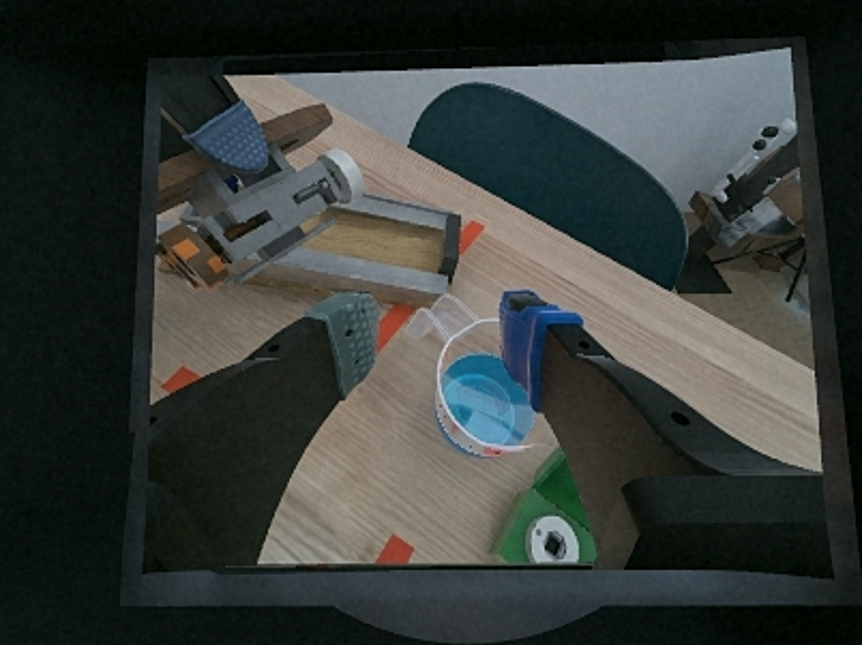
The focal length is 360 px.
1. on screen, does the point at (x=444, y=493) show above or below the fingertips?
The point at (x=444, y=493) appears below the fingertips in the image.
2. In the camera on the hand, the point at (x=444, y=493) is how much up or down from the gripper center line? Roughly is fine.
Jog 0.20 m down.
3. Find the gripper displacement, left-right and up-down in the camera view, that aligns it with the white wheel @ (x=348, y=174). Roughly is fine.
Move 0.06 m left and 0.02 m up to align with the white wheel @ (x=348, y=174).
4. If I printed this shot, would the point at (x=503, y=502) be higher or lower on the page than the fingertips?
The point at (x=503, y=502) is lower in the shot.
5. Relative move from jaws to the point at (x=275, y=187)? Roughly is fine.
About 0.09 m left, 0.02 m up and 0.08 m forward.
